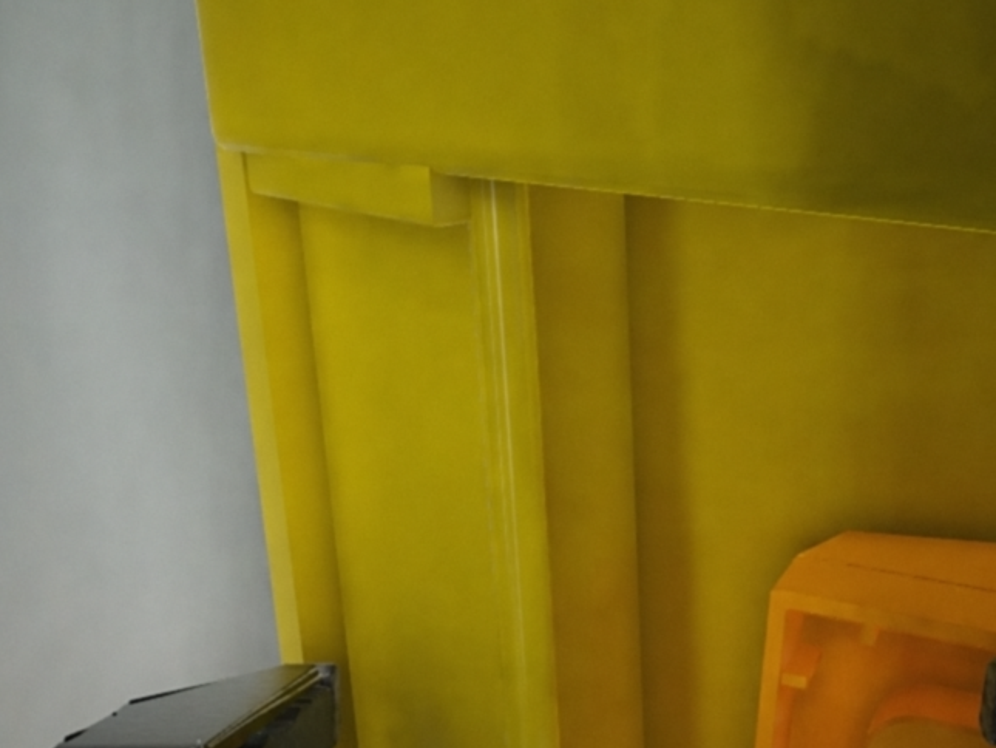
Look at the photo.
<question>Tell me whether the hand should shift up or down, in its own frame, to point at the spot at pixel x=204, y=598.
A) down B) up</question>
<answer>A</answer>
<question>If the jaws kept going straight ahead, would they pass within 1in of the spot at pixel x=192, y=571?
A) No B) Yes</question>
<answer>A</answer>
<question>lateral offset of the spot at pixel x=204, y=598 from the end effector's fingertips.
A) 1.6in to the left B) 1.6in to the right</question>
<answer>A</answer>
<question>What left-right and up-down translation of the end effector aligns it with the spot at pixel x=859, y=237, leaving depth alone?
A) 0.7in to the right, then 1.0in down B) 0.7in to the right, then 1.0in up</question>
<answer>B</answer>
